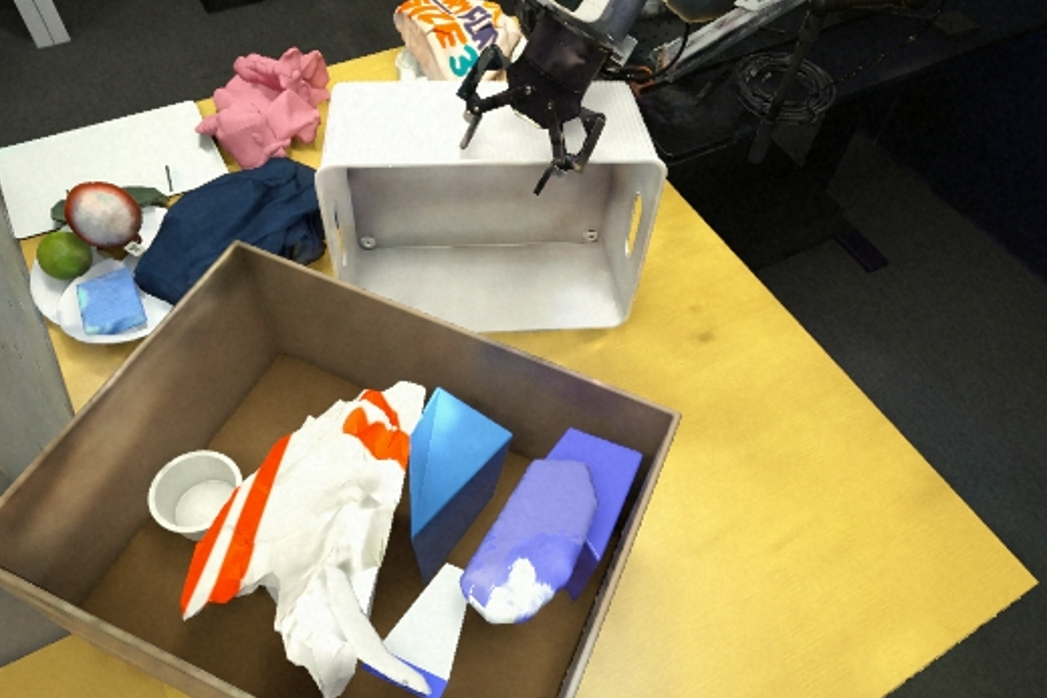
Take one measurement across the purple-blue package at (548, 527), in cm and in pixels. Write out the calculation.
True size: about 9.0 cm
Edge pixels: (507, 502), (601, 560)
Apparent size = sqrt((601 - 507)^2 + (560 - 502)^2) = 110 px
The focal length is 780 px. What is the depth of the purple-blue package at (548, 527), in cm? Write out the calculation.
Depth = focal length * true size / apparent size = 780 * 9.0 / 110 = 63.8 cm
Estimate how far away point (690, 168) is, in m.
2.177
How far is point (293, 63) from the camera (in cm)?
121.9
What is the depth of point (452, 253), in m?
1.134
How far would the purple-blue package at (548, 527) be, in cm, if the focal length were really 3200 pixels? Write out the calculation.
Depth = focal length * true size / apparent size = 3200 * 9.0 / 110 = 261.8 cm
